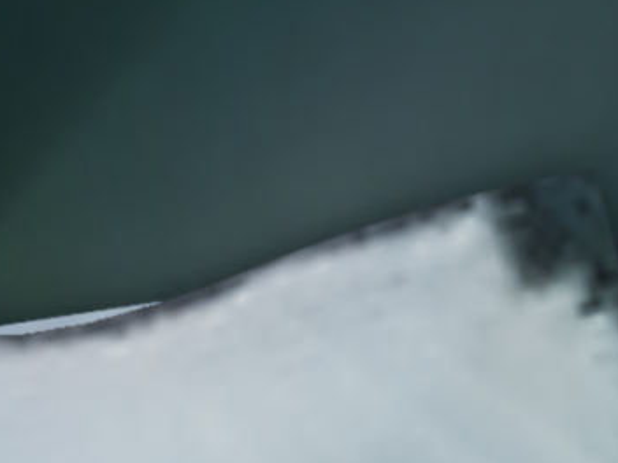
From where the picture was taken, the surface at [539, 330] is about 131mm away.
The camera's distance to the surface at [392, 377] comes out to 129mm.
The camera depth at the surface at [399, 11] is 140mm.
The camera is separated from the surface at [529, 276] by 132mm.
